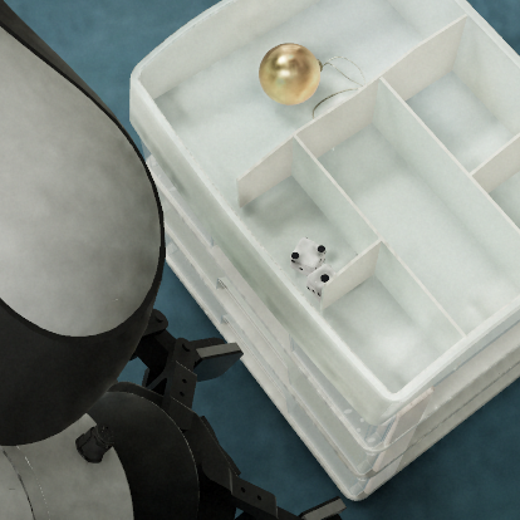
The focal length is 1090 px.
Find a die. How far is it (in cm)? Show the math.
Pixel: (309, 258)
Endpoints: (299, 272), (316, 242)
Apparent size = sqrt((316 - 299)^2 + (272 - 242)^2) = 34 px
Real size ≈ 1.7 cm
Distance from the camera = focal length * real size / apparent size = 1090 * 1.7 / 34 = 54.5 cm
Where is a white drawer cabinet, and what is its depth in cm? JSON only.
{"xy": [499, 173], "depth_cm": 54.0}
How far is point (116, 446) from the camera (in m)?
0.394
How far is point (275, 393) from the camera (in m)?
0.690
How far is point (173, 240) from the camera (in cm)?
66.3
